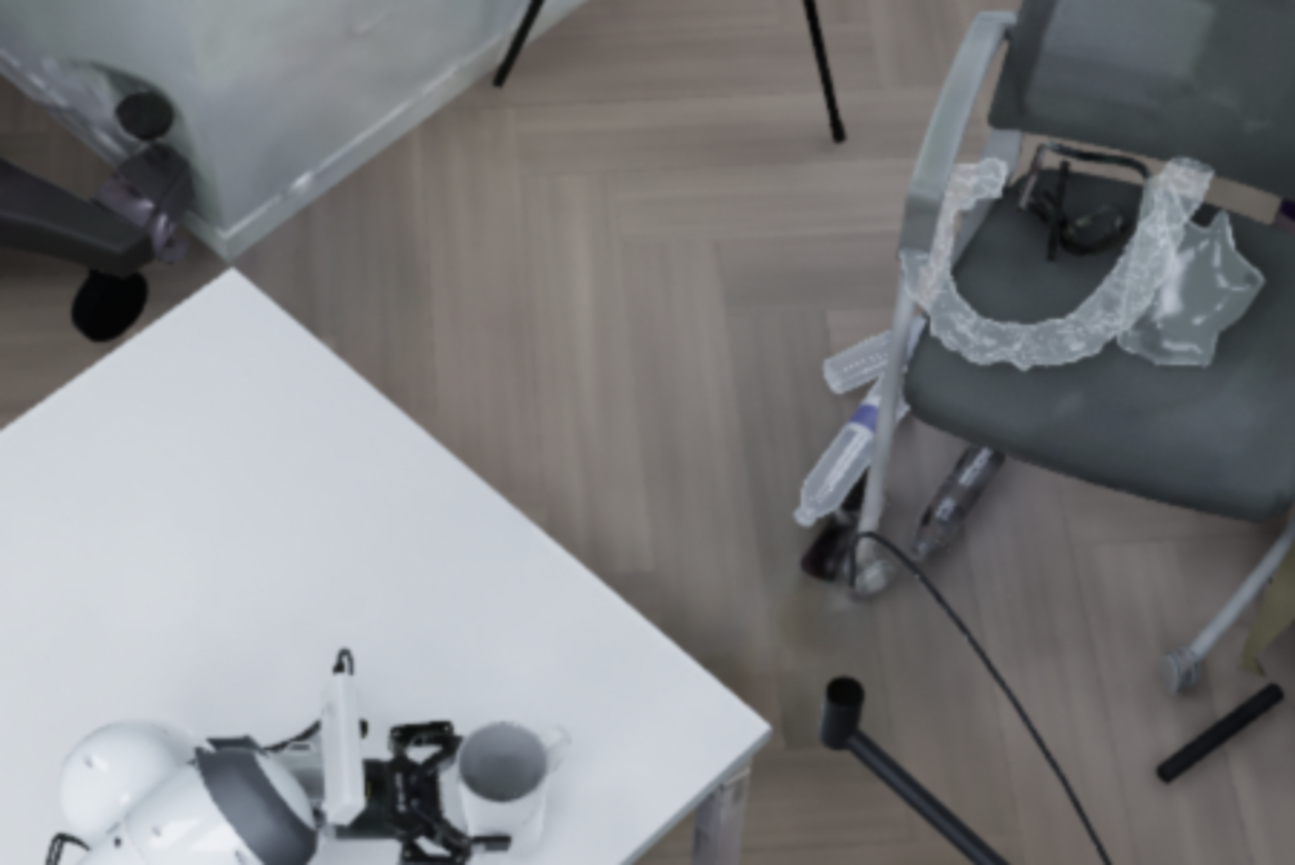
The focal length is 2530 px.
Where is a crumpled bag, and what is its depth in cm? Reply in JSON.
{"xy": [1210, 280], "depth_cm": 297.9}
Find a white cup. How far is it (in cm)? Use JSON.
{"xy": [515, 794], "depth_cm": 238.5}
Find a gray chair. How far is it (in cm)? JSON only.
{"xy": [1270, 21], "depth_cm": 298.0}
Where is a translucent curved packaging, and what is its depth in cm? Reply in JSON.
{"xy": [971, 182], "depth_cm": 315.2}
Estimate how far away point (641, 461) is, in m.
3.503
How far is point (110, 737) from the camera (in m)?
1.832
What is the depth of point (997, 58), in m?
3.929
